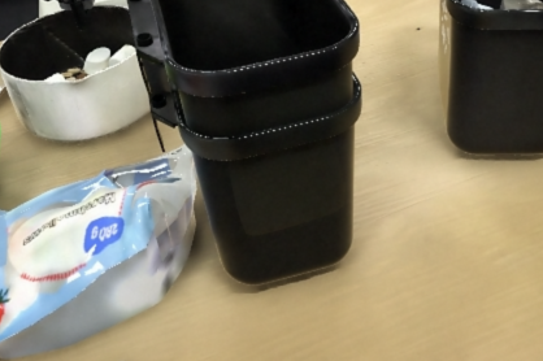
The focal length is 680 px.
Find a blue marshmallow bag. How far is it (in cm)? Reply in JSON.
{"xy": [124, 220], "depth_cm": 48.9}
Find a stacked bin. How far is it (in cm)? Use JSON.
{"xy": [292, 27], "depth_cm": 58.8}
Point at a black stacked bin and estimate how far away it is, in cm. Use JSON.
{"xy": [237, 252], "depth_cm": 49.4}
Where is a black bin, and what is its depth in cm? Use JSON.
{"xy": [512, 78], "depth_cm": 57.1}
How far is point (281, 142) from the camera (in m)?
0.43
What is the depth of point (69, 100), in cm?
67.3
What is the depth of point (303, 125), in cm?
43.1
